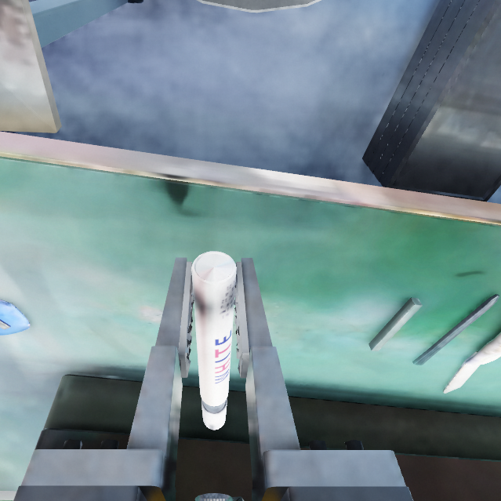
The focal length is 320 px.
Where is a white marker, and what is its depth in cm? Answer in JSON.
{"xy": [217, 348], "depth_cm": 13.7}
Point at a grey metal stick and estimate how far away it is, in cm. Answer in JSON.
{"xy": [445, 340], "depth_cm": 21.4}
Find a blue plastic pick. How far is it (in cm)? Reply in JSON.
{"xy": [11, 313], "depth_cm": 19.2}
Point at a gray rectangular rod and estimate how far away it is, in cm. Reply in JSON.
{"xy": [415, 302], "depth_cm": 18.5}
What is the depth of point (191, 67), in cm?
80.1
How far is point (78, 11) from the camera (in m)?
0.41
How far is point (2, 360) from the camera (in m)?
0.23
